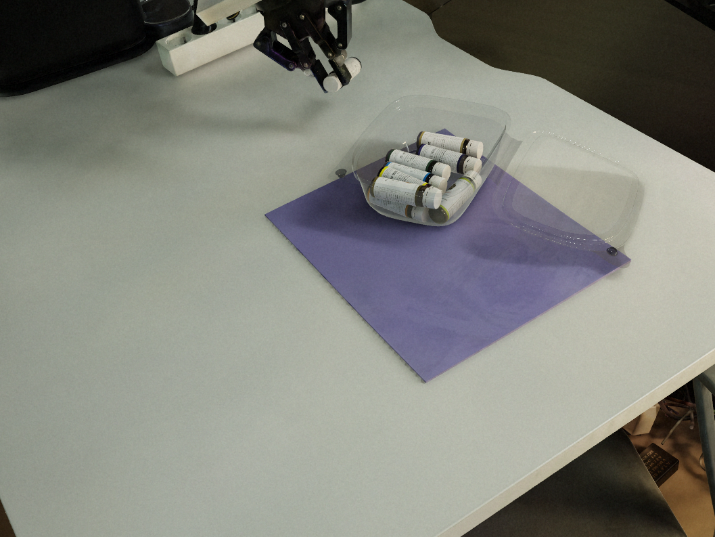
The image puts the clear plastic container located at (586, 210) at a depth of 38 inches.
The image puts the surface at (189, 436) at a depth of 34 inches.
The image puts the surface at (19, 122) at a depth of 52 inches.
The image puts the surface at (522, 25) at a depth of 113 inches.
